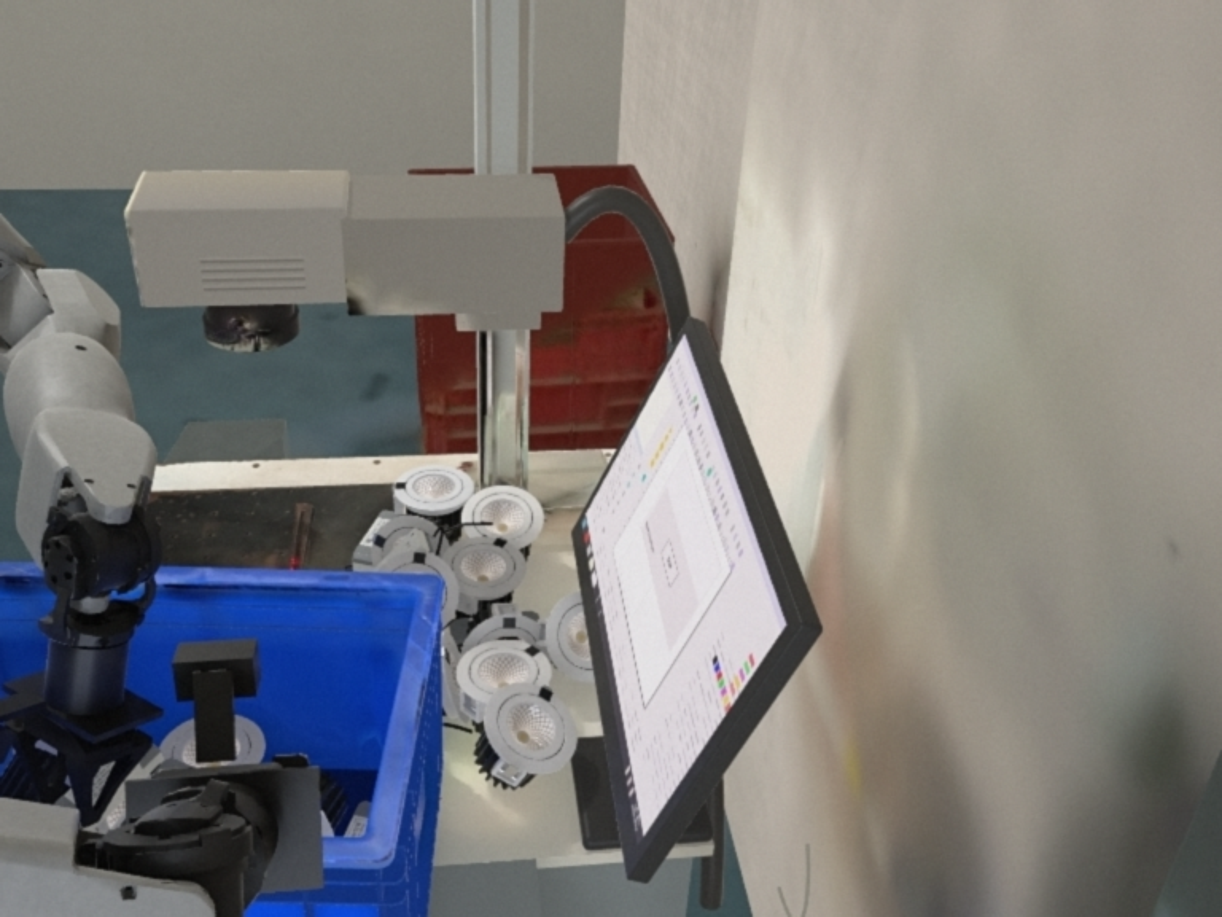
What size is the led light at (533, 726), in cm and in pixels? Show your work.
Actual span ≈ 9.3 cm
Edge pixels: (475, 756), (567, 709)
Span in pixels = sqrt((567 - 475)^2 + (756 - 709)^2) = 103 px
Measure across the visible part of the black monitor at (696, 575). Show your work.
Actual span ≈ 45.8 cm
Edge pixels: (695, 843), (698, 320)
Span in pixels = sqrt((698 - 695)^2 + (843 - 320)^2) = 523 px
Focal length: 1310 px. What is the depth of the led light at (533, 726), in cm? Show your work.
Distance = focal length * actual span / span in pixels = 1310 * 9.3 / 103 = 118.3 cm
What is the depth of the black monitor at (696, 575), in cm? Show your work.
Distance = focal length * actual span / span in pixels = 1310 * 45.8 / 523 = 114.7 cm
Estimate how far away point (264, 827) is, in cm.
67.5
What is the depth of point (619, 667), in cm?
110.6
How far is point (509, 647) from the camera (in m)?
1.233
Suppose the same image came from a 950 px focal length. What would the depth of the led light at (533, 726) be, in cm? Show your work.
Distance = focal length * actual span / span in pixels = 950 * 9.3 / 103 = 85.8 cm
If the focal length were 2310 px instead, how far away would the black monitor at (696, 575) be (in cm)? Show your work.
Distance = focal length * actual span / span in pixels = 2310 * 45.8 / 523 = 202.3 cm
